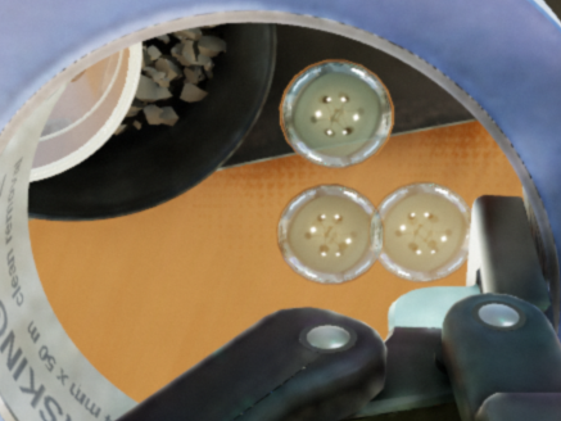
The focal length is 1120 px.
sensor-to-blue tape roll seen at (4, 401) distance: 159 mm.
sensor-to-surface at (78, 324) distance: 336 mm.
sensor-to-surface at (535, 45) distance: 134 mm.
